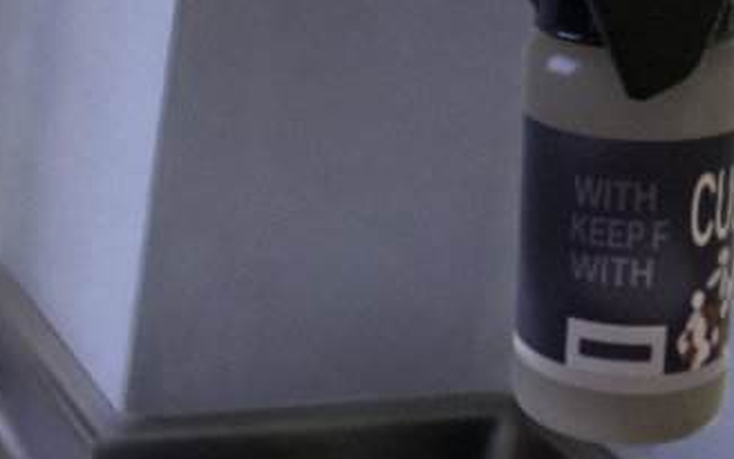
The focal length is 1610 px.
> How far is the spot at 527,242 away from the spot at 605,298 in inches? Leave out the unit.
0.7
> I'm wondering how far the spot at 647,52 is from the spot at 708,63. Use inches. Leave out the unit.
0.6
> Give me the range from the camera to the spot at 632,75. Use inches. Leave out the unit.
10.4
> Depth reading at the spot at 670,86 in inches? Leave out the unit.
10.5
